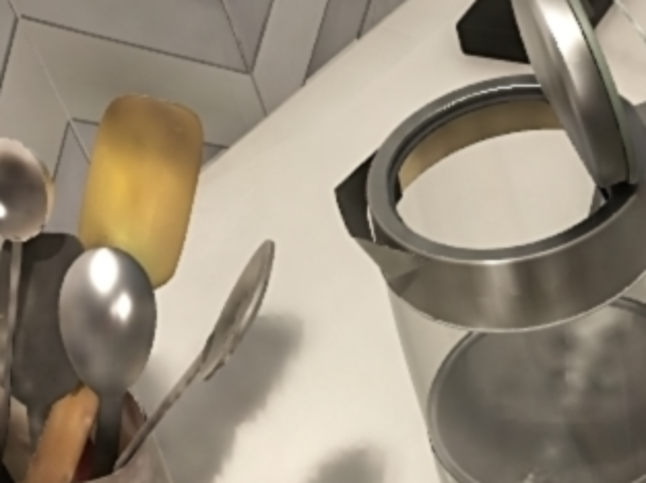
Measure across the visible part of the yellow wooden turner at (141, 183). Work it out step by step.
Real size ≈ 7.8 cm
Edges: (127, 251), (159, 99)
Size in the image = √((159 − 127)² + (251 − 99)²) = 155 px
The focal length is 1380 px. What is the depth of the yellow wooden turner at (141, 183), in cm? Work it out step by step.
Distance from the camera = focal length × real size ÷ size in the image = 1380 × 7.8 ÷ 155 = 69.4 cm
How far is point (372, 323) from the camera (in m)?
0.89
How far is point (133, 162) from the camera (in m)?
0.68
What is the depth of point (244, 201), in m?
1.00
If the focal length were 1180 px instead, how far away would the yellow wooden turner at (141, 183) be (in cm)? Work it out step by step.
Distance from the camera = focal length × real size ÷ size in the image = 1180 × 7.8 ÷ 155 = 59.4 cm
